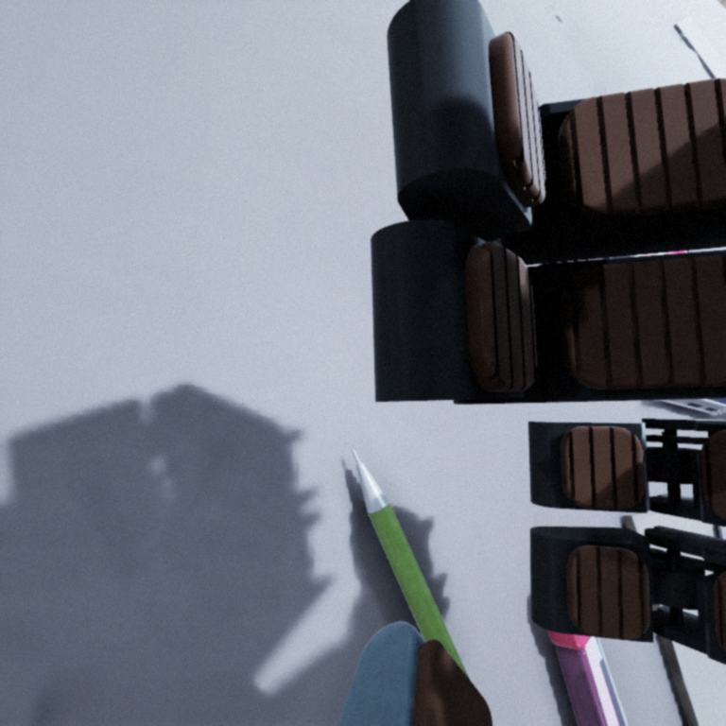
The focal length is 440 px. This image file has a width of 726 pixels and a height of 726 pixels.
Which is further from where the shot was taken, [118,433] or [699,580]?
[118,433]

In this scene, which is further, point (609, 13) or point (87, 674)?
point (609, 13)

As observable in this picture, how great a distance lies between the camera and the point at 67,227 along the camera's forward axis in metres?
0.123

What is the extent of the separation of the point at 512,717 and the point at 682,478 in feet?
0.319

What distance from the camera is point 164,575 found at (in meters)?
0.107

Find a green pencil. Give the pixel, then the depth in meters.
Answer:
[406, 559], 0.129 meters

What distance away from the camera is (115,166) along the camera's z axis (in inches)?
5.32

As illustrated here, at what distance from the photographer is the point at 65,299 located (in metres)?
0.116

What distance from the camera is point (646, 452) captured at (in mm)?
101

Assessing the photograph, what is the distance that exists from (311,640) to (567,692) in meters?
0.098

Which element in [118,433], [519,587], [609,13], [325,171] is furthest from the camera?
[609,13]

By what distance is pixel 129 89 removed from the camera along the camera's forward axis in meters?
0.146

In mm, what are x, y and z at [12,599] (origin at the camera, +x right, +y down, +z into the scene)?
(-73, 49, 93)

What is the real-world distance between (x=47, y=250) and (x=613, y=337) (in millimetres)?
134

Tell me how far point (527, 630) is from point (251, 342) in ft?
0.440

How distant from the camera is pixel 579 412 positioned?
0.672ft

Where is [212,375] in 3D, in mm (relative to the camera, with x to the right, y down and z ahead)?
(-44, 4, 128)

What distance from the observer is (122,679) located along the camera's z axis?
9.7 centimetres
